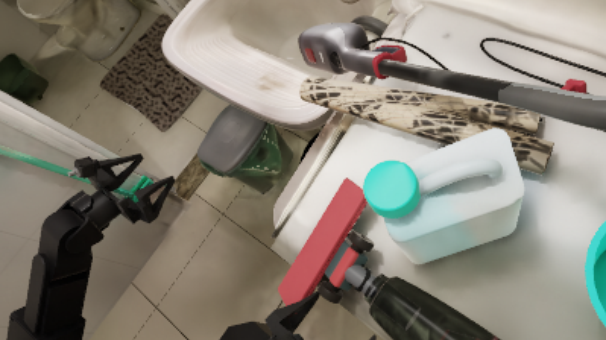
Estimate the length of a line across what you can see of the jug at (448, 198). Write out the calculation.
Real size ~ 15.9 cm
Opposite edges: (384, 220), (520, 174)
Apparent size = sqrt((520 - 384)**2 + (220 - 174)**2) = 144 px
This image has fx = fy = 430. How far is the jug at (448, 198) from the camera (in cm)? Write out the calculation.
Distance from the camera = focal length * real size / apparent size = 430 * 15.9 / 144 = 47.5 cm
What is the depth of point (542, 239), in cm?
58.4
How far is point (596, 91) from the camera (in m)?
0.617
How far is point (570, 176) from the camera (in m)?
0.594
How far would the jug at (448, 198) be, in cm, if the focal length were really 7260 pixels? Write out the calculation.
Distance from the camera = focal length * real size / apparent size = 7260 * 15.9 / 144 = 801.6 cm
